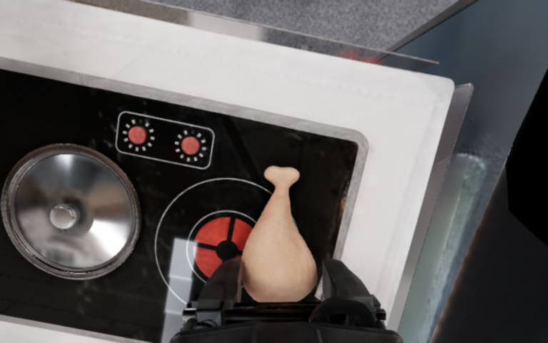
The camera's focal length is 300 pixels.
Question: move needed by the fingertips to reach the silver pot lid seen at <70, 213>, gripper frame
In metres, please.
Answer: 0.14 to the left / 0.04 up / 0.01 forward

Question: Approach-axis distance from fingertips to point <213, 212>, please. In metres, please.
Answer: 0.03

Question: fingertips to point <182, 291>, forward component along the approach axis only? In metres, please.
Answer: 0.03

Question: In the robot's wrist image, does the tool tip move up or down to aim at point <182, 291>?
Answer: down

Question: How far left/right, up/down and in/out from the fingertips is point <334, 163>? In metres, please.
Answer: 0.04 to the right / 0.07 up / 0.03 forward

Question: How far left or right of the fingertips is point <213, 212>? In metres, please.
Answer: 0.05 to the left

